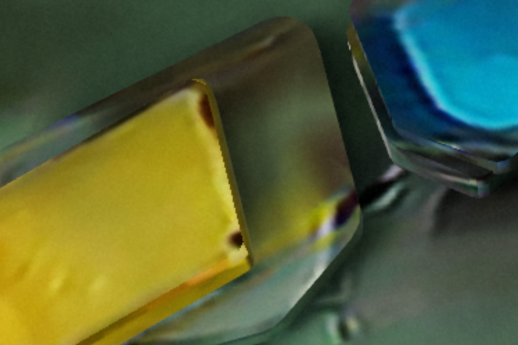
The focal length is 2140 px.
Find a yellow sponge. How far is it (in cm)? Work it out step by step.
Position in the image: (125, 215)
Edges: (51, 159), (147, 328)
Size in the image = sqrt((147 - 51)**2 + (328 - 159)**2) = 194 px
Real size ~ 7.4 cm
Distance = focal length * real size / size in the image = 2140 * 7.4 / 194 = 81.6 cm
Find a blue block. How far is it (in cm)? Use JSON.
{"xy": [510, 27], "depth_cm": 80.6}
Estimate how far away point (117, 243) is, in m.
0.787
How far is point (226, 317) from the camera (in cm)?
79.5
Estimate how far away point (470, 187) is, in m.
0.811
